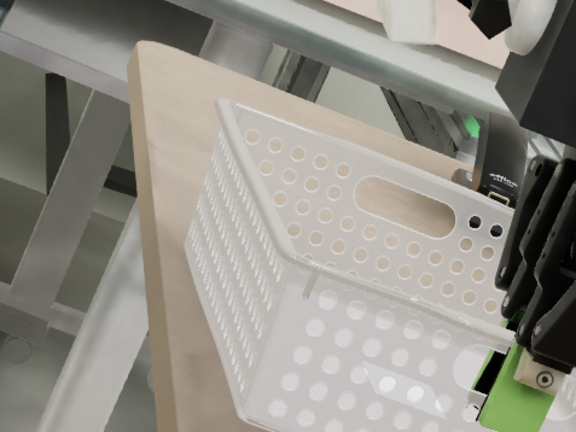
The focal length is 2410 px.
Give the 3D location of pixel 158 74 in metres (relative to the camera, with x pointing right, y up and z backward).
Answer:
(-0.081, 0.089, -1.517)

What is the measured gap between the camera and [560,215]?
35.78 inches

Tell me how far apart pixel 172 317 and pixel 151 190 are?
193 mm

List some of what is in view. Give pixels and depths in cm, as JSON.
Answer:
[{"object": "white basket", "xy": [403, 369], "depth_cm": 93.8}]

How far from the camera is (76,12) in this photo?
2.515 meters

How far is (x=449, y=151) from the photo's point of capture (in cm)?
252.2

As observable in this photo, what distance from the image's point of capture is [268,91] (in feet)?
5.261

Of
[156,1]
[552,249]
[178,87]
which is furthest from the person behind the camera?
[156,1]

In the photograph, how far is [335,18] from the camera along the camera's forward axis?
8.283ft

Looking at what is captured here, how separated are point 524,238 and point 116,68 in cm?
145.1

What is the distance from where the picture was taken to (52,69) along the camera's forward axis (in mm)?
2319

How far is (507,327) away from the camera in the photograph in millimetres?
939

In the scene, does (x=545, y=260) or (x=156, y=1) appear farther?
(x=156, y=1)

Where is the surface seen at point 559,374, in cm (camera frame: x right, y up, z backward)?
(10.3, -6.0, -91.4)

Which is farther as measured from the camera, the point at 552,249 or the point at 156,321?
the point at 156,321

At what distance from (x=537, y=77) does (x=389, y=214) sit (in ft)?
1.813

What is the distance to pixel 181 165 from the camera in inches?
52.54

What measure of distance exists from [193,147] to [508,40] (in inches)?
19.96
